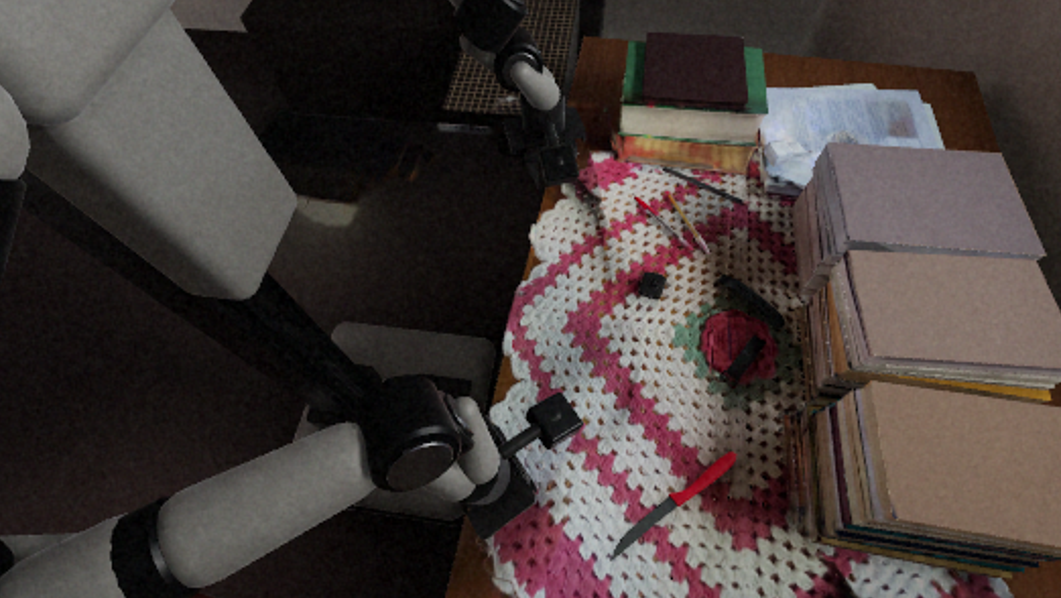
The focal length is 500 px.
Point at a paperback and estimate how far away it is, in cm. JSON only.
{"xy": [1019, 479], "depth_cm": 47.5}
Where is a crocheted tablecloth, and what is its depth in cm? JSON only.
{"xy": [559, 558], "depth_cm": 61.1}
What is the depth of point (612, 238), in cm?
84.1
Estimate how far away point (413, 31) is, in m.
1.727
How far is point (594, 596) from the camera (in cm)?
59.1
